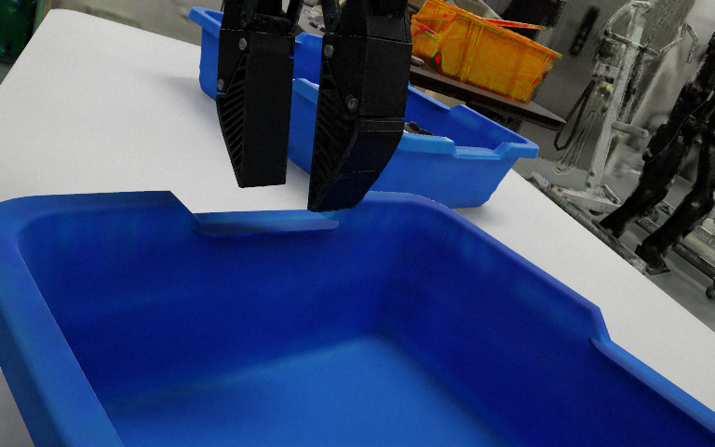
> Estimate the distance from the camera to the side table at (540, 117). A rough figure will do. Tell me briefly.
Around 160 centimeters.
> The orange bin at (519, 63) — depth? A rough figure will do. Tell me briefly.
The camera is 160 centimeters from the orange bin at (519, 63).
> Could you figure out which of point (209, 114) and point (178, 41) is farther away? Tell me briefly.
I'd go with point (178, 41).
